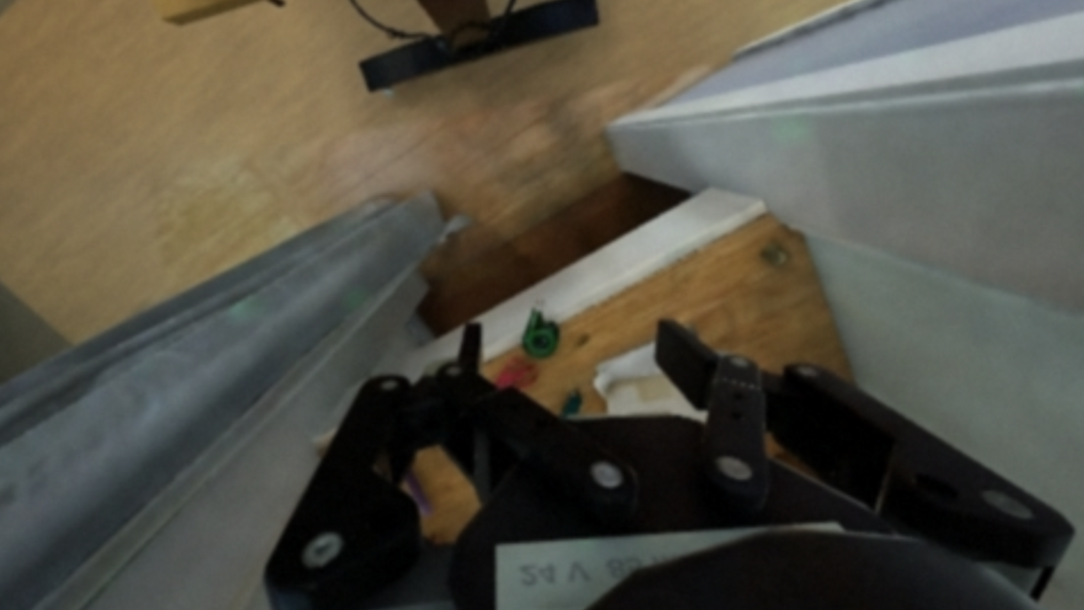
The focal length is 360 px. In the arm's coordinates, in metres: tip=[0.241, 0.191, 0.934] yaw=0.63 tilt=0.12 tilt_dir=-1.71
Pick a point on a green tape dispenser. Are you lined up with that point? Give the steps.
Green tape dispenser: at (532, 335)
Where the gripper would land: (529, 171)
Error right in the picture ~ -0.005 m
Error up in the picture ~ -0.161 m
Picture right, in the arm's axes = (cos(yaw), sin(yaw)) = (cos(0.63), sin(0.63)) = (0.808, 0.589)
Picture up, in the arm's axes = (-sin(yaw), cos(yaw)) = (-0.589, 0.808)
Move = error right * picture right + error up * picture up = -0.005 * (0.808, 0.589) + (-0.161) * (-0.589, 0.808) = (0.091, -0.133) m
Goal = tip + move = (0.241, 0.191) + (0.091, -0.133) = (0.332, 0.058) m
Length of the move = sqrt(0.091**2 + (-0.133)**2) = 0.161 m
Lined up (within 0.02 m)? 0.161 >= 0.02, so no
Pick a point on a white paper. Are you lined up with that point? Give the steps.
White paper: at (619, 365)
Where the gripper would land: (529, 171)
Error right in the picture ~ 0.122 m
Error up in the picture ~ -0.213 m
Picture right, in the arm's axes = (cos(yaw), sin(yaw)) = (cos(0.63), sin(0.63)) = (0.808, 0.589)
Picture up, in the arm's axes = (-sin(yaw), cos(yaw)) = (-0.589, 0.808)
Move = error right * picture right + error up * picture up = 0.122 * (0.808, 0.589) + (-0.213) * (-0.589, 0.808) = (0.224, -0.100) m
Goal = tip + move = (0.241, 0.191) + (0.224, -0.100) = (0.465, 0.091) m
Length of the move = sqrt(0.224**2 + (-0.100)**2) = 0.245 m
Lined up (within 0.02 m)? 0.245 >= 0.02, so no
